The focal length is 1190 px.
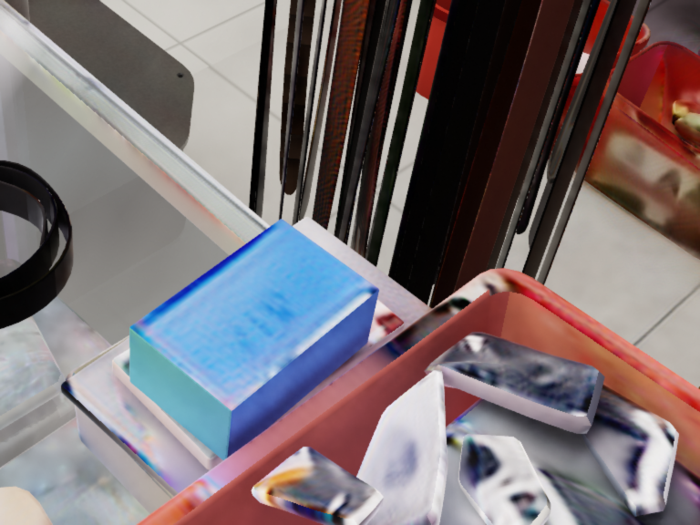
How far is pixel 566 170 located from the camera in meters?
1.366

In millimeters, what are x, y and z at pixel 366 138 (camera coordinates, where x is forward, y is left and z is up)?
(1316, -19, 138)

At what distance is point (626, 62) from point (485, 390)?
2.479 ft

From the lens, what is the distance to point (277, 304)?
0.773m

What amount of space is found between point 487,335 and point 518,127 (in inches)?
16.96

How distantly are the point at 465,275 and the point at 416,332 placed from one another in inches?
21.83

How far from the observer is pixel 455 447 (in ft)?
2.486

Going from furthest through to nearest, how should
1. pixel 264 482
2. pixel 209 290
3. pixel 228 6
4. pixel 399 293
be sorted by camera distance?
pixel 228 6
pixel 399 293
pixel 209 290
pixel 264 482

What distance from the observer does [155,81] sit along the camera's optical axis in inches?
78.69

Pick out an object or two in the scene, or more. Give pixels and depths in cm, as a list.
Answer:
- flat white box (118, 371): 79.7 cm
- blue box (278, 313): 76.8 cm
- dark belt (15, 192): 98.2 cm

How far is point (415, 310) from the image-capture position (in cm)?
88.3

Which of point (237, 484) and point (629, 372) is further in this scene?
point (629, 372)

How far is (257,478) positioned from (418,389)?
0.116 metres

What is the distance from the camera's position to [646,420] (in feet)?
2.594

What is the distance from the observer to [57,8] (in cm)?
209.7

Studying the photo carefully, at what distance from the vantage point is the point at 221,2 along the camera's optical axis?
109.89 inches

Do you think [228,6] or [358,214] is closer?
[358,214]

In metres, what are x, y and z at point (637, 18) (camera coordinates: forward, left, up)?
(1.385, -0.334, 0.284)
